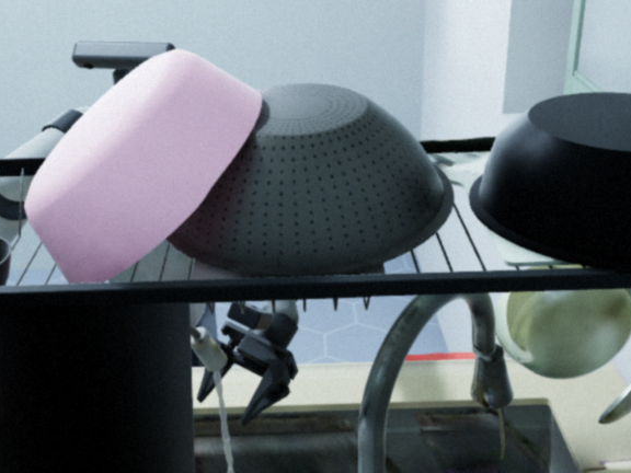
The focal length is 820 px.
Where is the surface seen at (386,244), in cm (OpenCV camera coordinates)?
(5.5, 0.6, 63.9)

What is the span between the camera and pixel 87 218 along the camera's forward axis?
2.024 ft

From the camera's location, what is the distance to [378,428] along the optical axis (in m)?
0.765

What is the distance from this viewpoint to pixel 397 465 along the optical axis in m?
1.304

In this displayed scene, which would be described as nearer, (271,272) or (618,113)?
(271,272)

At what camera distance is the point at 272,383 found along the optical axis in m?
1.015

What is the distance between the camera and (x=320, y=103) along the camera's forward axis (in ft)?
2.270

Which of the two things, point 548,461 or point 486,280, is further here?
point 548,461

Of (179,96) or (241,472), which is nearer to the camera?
(179,96)

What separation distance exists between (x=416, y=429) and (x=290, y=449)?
0.199m

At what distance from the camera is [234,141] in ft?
2.068

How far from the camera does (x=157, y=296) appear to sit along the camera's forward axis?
596 mm

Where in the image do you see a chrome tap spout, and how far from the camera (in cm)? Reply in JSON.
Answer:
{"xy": [401, 341], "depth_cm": 75.9}

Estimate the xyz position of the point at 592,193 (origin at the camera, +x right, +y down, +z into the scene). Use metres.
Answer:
(0.202, -0.032, 0.600)

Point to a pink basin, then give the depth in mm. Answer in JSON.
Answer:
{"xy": [191, 116], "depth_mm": 620}

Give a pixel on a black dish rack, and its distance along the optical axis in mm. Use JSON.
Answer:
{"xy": [220, 291], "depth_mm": 596}

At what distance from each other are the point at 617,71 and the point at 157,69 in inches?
49.50

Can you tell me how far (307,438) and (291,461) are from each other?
52 mm

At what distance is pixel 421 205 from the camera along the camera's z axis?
0.665 meters

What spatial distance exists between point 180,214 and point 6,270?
0.546 feet
